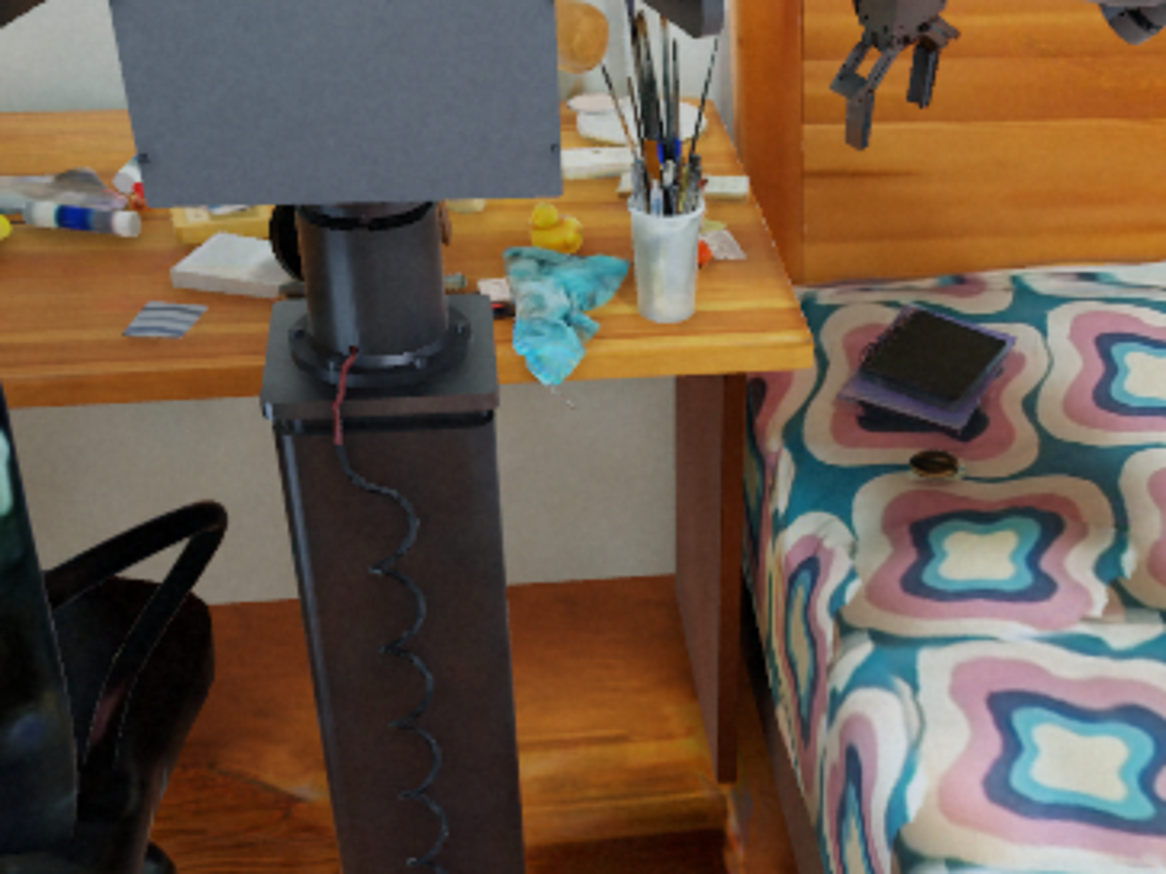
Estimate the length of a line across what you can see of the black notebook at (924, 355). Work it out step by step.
Actual size ≈ 13.0 cm
Edges: (878, 338), (982, 378)
Size in the image = √((982 − 878)² + (378 − 338)²) = 111 px
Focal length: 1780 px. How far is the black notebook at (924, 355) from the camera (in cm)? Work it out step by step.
Depth = focal length × actual size / size in the image = 1780 × 13.0 / 111 = 208.5 cm
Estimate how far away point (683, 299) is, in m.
1.64
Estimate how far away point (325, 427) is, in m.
1.30
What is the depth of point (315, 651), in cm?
140.8
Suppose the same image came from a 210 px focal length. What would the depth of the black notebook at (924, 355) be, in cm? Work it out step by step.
Depth = focal length × actual size / size in the image = 210 × 13.0 / 111 = 24.6 cm
